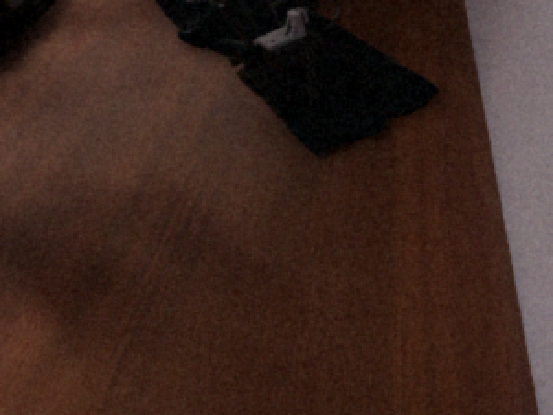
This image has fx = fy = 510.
So how far away from us is point (x=309, y=206) in this picture? about 64.7 centimeters
what is distance of point (x=197, y=208) to the camera about 64.5 centimeters
What depth would a depth sensor at the camera report for point (x=204, y=193)? about 66.1 centimeters
How far do you reckon point (x=135, y=79) is from point (x=180, y=349)? about 44.7 centimeters
distance from camera to point (x=225, y=43)? about 84.8 centimeters
Depth of point (x=96, y=54) from the viewer? about 84.9 centimeters
